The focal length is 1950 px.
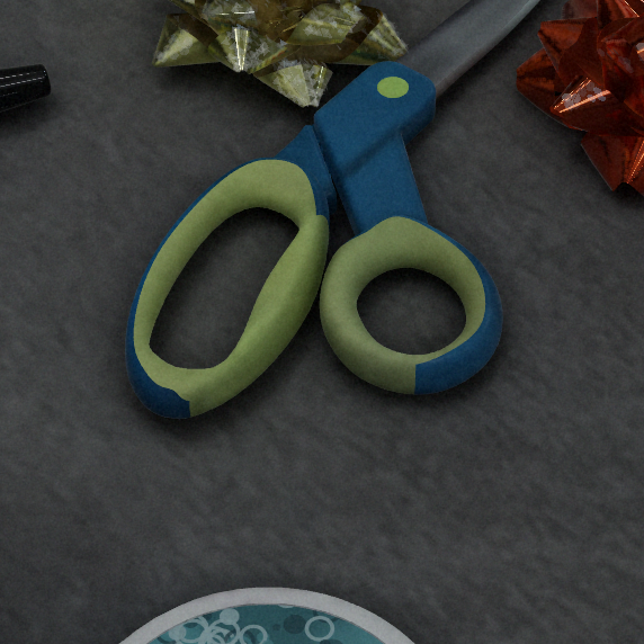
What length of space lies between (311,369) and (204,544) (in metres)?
0.055

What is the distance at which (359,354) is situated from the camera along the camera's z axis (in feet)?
1.447

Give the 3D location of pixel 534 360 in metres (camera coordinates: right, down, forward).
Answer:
(0.049, 0.009, 0.453)

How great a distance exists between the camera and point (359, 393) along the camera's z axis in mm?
448

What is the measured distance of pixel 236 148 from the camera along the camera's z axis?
0.504m

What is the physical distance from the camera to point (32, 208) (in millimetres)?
490

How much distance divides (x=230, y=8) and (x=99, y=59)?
0.047 meters

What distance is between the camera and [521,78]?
51.1cm

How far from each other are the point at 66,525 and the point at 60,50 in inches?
6.30

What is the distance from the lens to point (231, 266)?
1.559 ft

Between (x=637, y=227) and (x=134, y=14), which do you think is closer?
(x=637, y=227)

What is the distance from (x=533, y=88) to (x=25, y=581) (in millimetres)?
190

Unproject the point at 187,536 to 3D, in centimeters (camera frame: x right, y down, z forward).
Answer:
(-2.9, 4.6, 42.1)

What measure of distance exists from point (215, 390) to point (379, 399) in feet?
0.127

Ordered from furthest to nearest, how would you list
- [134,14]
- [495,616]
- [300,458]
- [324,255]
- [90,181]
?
[134,14], [90,181], [324,255], [300,458], [495,616]

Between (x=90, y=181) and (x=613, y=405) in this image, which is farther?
(x=90, y=181)

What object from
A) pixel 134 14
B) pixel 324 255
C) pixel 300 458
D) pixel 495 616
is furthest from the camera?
pixel 134 14

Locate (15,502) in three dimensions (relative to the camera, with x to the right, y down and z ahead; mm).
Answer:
(-67, 40, 429)

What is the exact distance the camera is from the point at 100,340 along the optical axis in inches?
18.13

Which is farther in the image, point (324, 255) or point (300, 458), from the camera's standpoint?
point (324, 255)

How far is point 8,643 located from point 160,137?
15.6 centimetres

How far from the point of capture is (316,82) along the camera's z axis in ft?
1.655

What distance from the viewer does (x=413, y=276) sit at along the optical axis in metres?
0.472
